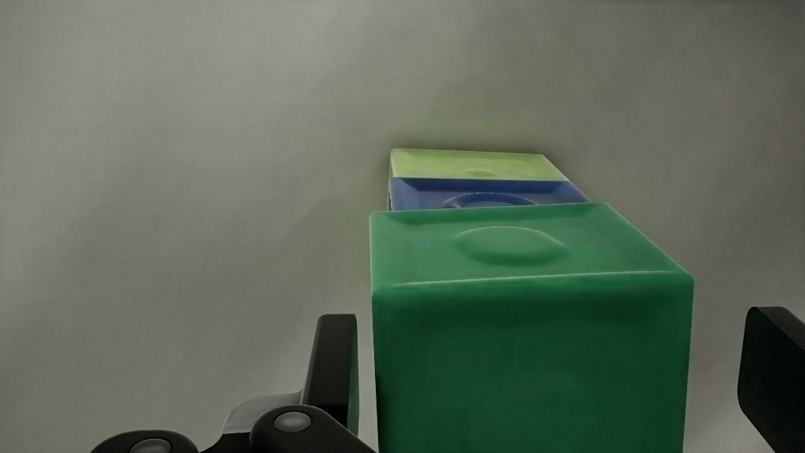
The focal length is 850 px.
The point at (26, 349) is located 21.6 cm from the end effector's fingertips.
The point at (80, 434) is located 21.8 cm from the end effector's fingertips.
The point at (525, 207) is located 3.0 cm from the end effector's fingertips.
